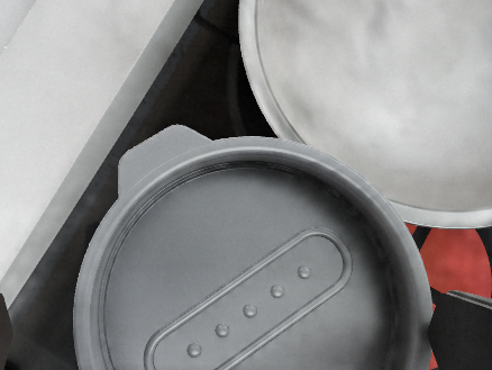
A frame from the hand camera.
whats the distance to the spot at (456, 32) from the gripper fingers
(Unit: cm) Leave out the unit.
Answer:
11.4
If the gripper moves 10 centimetres in the direction it points, is it still short of the spot at (57, 181), or not?
Answer:
no
Give the lateral move that would center the gripper on the spot at (57, 181). (Unit: cm)
Answer:
4.3 left
